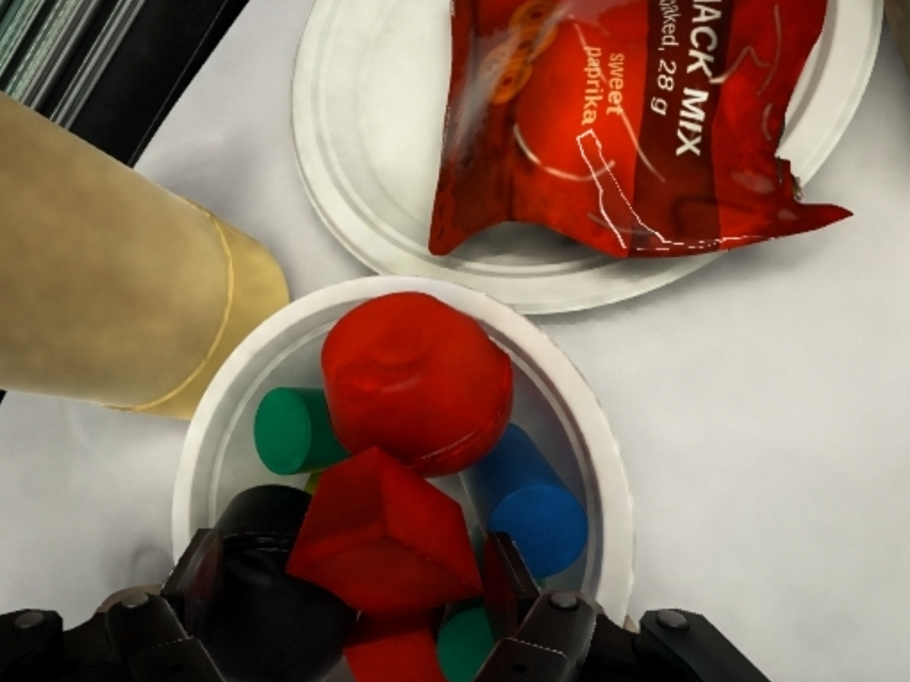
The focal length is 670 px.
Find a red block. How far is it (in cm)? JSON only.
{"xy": [363, 522], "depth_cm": 17.6}
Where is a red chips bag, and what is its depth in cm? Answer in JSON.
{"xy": [627, 120], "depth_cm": 21.0}
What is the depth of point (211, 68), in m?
0.36
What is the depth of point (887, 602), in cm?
20.3
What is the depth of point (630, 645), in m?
0.13
